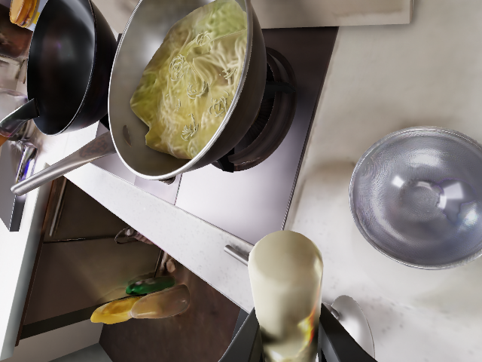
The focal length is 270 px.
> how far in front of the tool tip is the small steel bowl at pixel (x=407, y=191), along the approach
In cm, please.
Approx. 23.9 cm.
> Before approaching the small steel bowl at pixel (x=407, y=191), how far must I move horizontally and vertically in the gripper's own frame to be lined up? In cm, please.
It's 16.7 cm right and 3.4 cm down in the gripper's frame.
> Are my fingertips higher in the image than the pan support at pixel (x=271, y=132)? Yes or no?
No.
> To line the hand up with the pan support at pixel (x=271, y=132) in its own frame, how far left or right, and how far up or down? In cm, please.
The sideways and vertical offset from the gripper's axis to the pan support at pixel (x=271, y=132) is 0.7 cm left and 2.6 cm up.
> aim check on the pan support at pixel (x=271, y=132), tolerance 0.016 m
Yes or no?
No
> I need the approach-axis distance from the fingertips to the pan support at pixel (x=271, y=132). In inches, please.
Roughly 13.9 in ahead of the tips.
